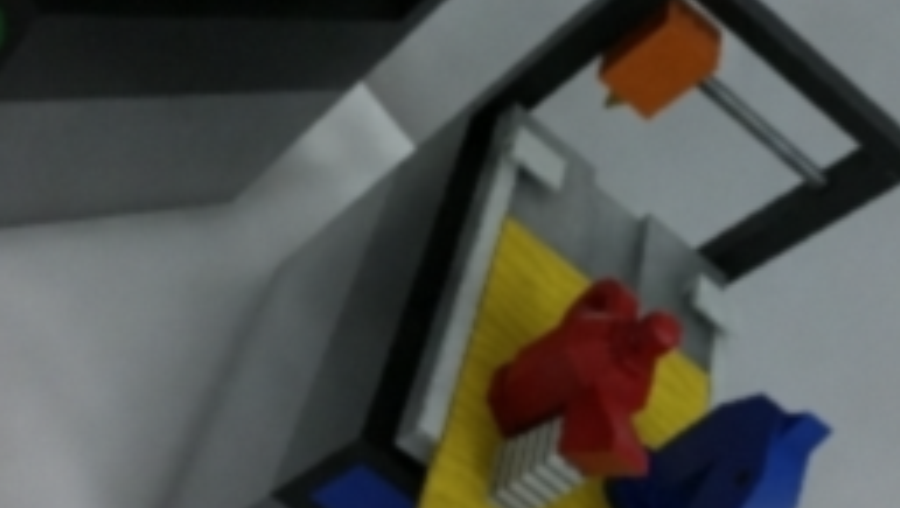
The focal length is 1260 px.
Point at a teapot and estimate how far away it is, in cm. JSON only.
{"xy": [593, 355], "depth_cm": 34.7}
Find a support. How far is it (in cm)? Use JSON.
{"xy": [523, 478], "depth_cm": 34.2}
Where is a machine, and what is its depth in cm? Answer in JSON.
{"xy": [337, 373], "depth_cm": 42.2}
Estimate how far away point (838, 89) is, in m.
0.44
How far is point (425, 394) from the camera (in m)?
0.37
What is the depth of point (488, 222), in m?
0.42
